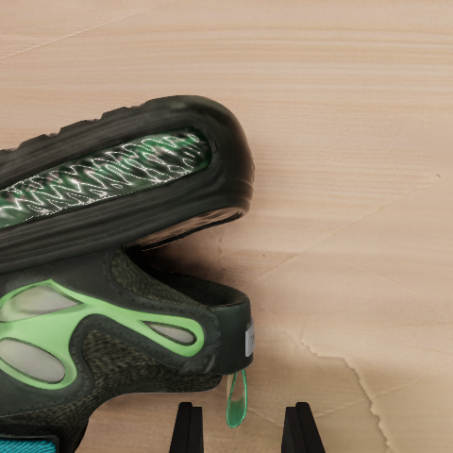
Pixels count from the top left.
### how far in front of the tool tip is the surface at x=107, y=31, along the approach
132 mm

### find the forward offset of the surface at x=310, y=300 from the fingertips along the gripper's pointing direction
51 mm

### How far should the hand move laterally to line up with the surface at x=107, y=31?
69 mm to the left

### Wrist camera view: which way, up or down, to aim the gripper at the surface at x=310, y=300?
Up

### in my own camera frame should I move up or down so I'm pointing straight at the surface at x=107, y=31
Up

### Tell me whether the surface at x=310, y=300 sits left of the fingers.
Nope

